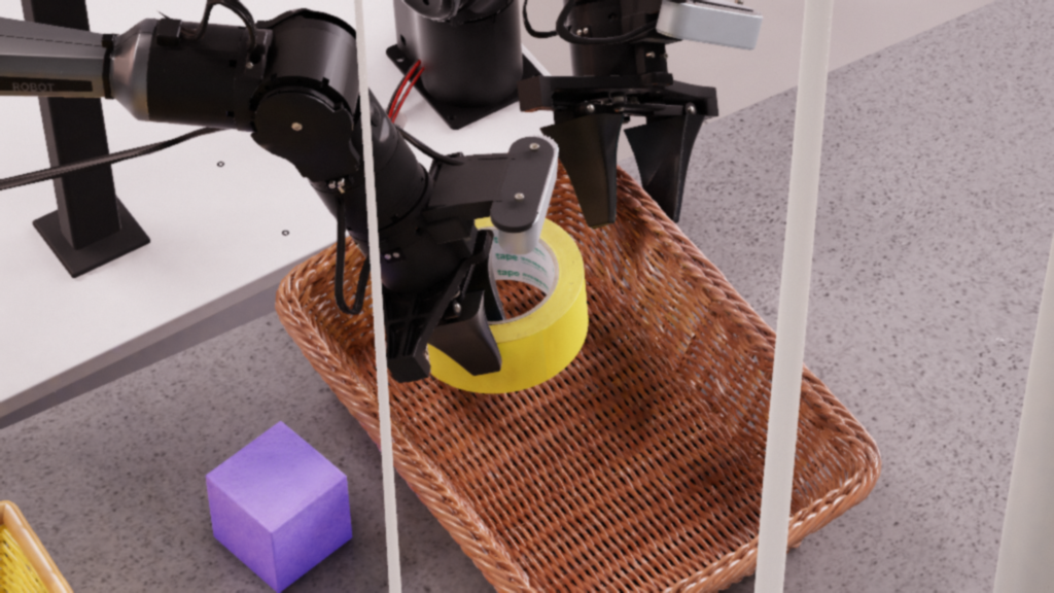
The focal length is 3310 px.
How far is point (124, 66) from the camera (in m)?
1.804
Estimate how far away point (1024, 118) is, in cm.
218.9
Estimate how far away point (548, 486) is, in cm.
198.0
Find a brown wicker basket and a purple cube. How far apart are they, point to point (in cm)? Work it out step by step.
Brown wicker basket: pixel (441, 495), depth ≈ 190.8 cm
Purple cube: pixel (251, 504), depth ≈ 191.1 cm
Gap across the image ≈ 11.0 cm
Depth gap = 191.1 − 190.8 = 0.3 cm
Distance = √(gap across the image² + depth gap²) = √(11.0² + 0.3²) = 11.0 cm
